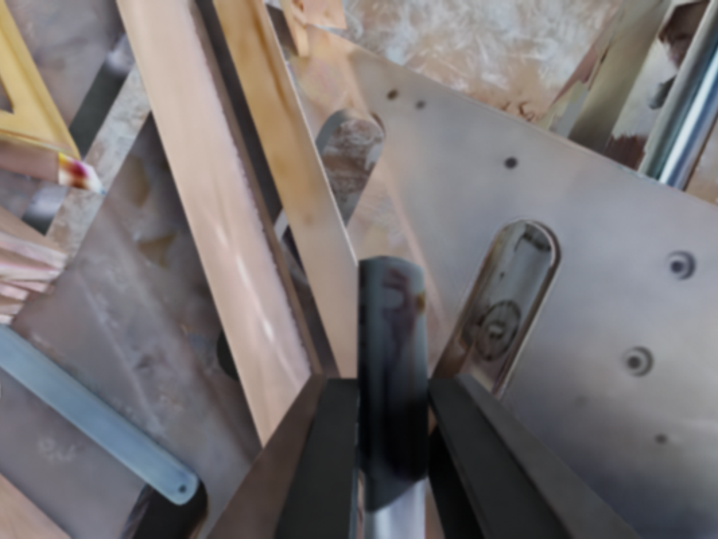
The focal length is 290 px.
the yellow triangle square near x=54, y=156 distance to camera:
0.17 metres
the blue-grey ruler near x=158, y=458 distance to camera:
0.18 metres
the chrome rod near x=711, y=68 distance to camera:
0.25 metres
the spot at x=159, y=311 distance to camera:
0.18 metres
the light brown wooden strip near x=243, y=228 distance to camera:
0.15 metres
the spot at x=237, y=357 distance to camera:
0.15 metres
